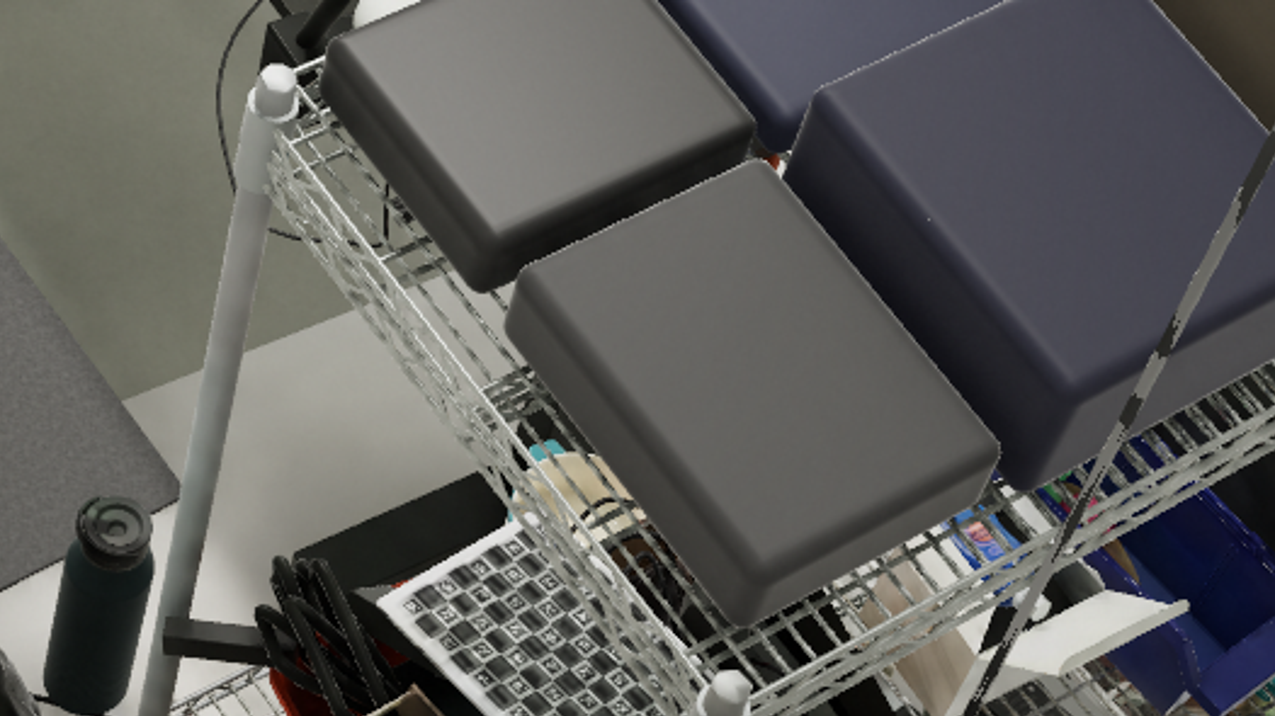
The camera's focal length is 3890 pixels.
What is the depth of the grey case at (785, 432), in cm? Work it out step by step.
Actual size ≈ 26.6 cm
Edges: (621, 221), (881, 555)
Size in pixels = sqrt((881 - 621)^2 + (555 - 221)^2) = 423 px
Distance = focal length * actual size / size in pixels = 3890 * 26.6 / 423 = 244.6 cm
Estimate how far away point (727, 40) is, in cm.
255.5
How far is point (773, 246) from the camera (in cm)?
243.5
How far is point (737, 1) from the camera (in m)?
2.574
